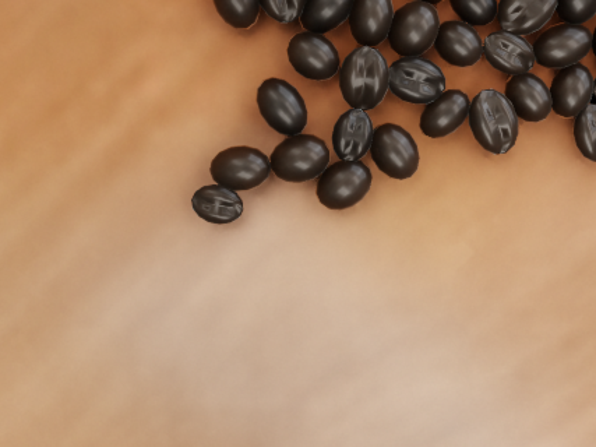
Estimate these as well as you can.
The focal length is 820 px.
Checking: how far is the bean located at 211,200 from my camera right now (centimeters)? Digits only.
13.5
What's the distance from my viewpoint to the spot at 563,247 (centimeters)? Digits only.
14.1
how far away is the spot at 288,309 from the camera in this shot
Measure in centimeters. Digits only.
14.4
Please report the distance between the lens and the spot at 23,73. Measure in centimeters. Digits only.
13.5
